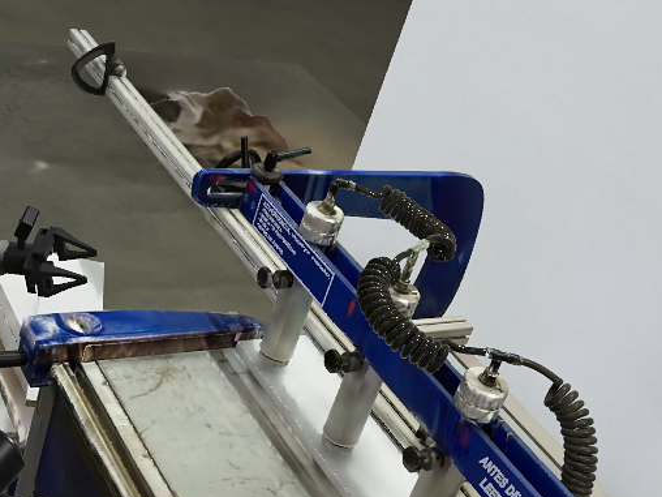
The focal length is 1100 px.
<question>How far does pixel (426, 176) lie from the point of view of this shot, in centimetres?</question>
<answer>roughly 191 cm</answer>
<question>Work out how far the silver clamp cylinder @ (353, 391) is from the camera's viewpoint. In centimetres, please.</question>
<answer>roughly 150 cm</answer>
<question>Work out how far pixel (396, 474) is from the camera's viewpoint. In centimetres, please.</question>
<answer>roughly 157 cm</answer>
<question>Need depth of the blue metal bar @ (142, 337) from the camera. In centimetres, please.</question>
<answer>roughly 163 cm</answer>
